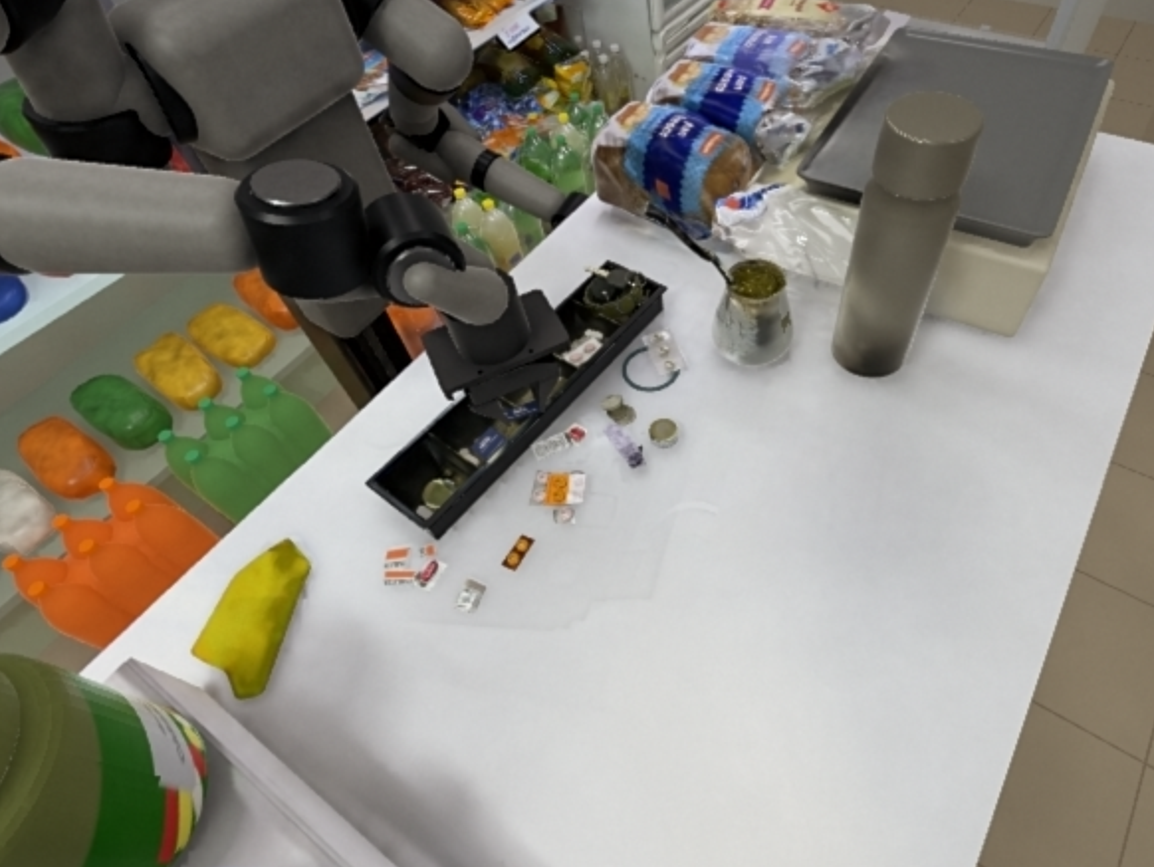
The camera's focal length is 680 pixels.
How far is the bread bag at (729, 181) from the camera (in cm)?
73.1
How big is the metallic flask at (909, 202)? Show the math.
Physical size ≈ 25.3 cm
Opposite edges: (859, 376), (941, 93)
Size in pixels = √((941 - 859)² + (376 - 93)²) = 295 px
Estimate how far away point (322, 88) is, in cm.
70.3
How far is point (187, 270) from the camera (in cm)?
38.2
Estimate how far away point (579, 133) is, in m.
2.337
